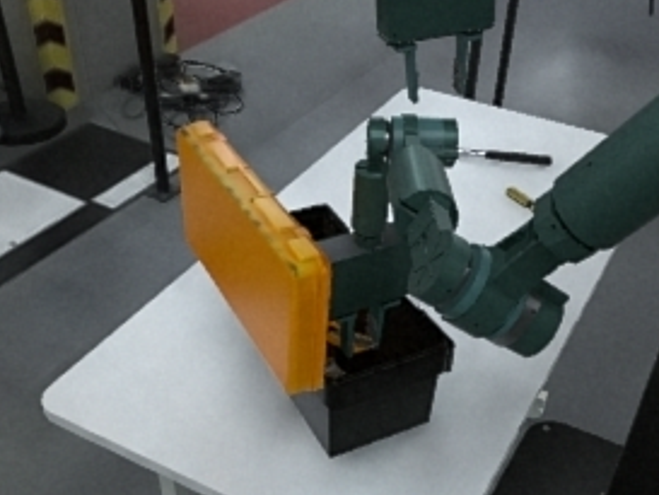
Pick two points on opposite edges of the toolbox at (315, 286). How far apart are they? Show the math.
Physical size: about 47.1 cm
Edge pixels: (205, 121), (411, 429)
Size in pixels = sqrt((411 - 205)^2 + (429 - 121)^2) = 371 px
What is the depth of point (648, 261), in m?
2.750
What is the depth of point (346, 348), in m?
1.101
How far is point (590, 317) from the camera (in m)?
2.518
